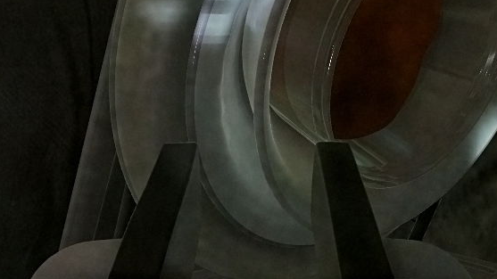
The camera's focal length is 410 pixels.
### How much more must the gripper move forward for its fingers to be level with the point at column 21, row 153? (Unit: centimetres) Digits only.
10.3

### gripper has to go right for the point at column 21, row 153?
No.

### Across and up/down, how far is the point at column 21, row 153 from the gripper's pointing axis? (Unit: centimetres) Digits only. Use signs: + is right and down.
(-12.3, 6.0)

